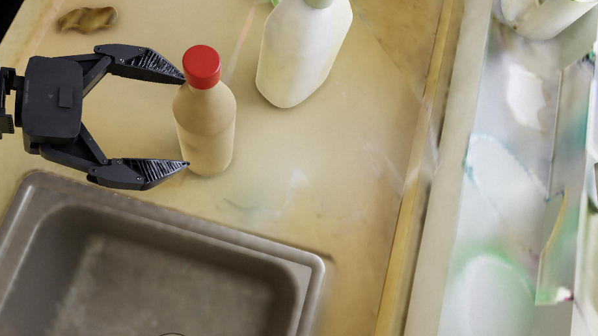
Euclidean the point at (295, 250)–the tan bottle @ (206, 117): 227 mm
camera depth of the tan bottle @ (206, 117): 466 mm
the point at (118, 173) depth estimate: 468 mm
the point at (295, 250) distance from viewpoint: 613 mm
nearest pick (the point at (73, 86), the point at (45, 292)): the point at (73, 86)
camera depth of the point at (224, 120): 483 mm
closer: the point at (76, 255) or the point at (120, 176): the point at (120, 176)
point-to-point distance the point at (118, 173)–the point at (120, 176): 3 mm
